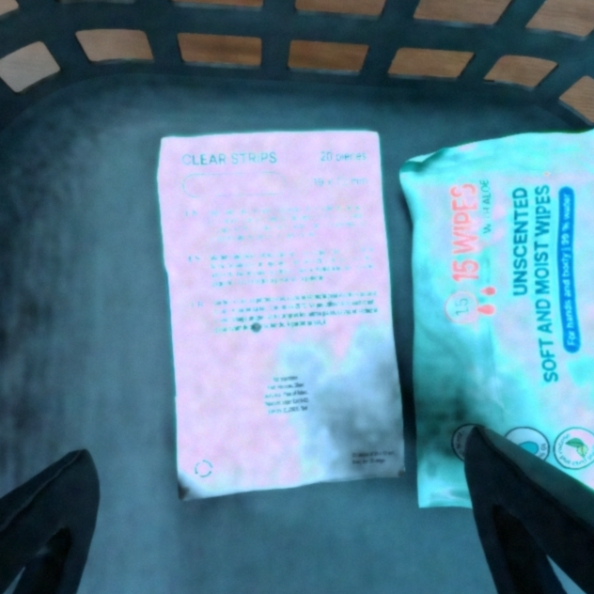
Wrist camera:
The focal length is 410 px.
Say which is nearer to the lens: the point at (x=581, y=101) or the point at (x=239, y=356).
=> the point at (x=239, y=356)
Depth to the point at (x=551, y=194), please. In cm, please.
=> 12.4cm
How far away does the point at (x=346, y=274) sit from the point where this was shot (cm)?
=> 12.3cm
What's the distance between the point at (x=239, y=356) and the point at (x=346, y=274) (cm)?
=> 4.0cm
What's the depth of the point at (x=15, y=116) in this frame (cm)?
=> 12.8cm
